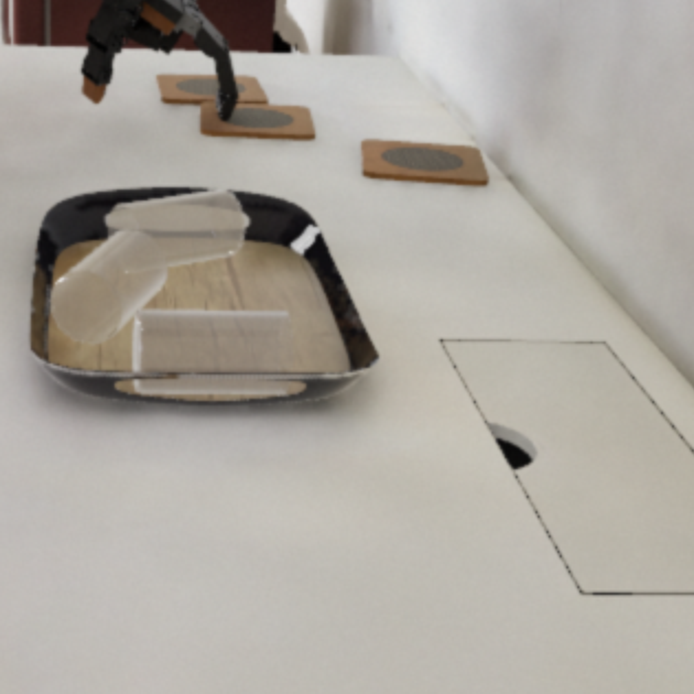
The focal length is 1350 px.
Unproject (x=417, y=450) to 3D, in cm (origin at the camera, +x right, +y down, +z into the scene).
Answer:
(5.2, 7.9, 102.9)

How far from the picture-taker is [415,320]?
4.154 feet

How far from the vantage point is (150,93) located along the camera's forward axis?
1.961 meters

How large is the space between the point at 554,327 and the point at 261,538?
1.588 ft

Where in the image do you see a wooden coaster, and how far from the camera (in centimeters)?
(239, 122), 182.4 centimeters

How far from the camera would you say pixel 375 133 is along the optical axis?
1.856m

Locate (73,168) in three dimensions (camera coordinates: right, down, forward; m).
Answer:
(-0.324, -0.211, 1.606)

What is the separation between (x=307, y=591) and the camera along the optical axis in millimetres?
837

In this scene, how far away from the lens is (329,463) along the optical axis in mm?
995

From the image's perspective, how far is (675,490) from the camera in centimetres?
101.3

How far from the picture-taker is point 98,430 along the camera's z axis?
1.005 m

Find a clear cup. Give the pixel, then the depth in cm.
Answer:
(95, 294), 111.1 cm

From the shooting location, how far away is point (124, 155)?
5.486 ft
